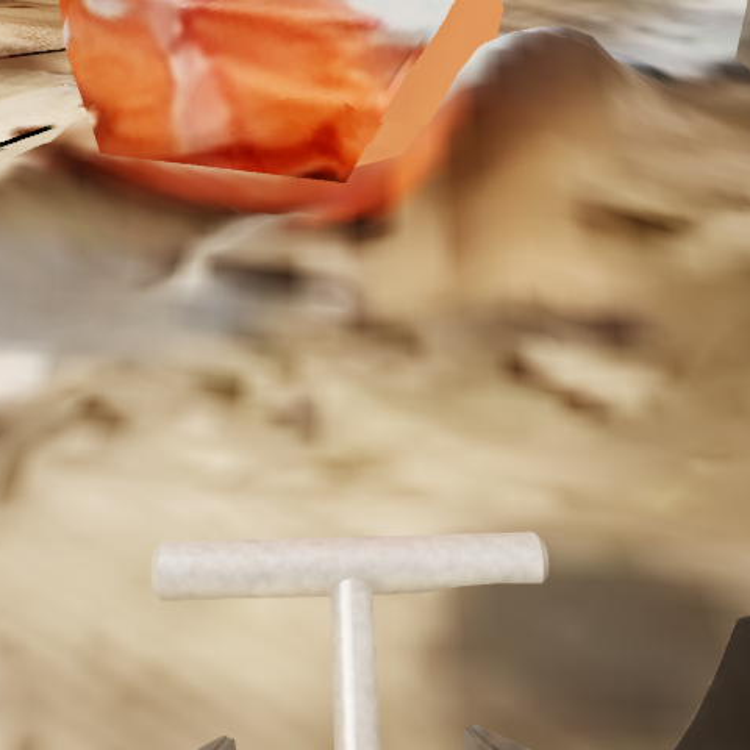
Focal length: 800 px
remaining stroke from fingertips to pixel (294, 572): 2.1 inches.
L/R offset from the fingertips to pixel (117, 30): Left: 3.0 inches.
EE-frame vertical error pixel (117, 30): Up: 4.6 inches.
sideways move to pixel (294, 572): Left: 0.5 inches.
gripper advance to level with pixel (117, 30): 8.1 inches.
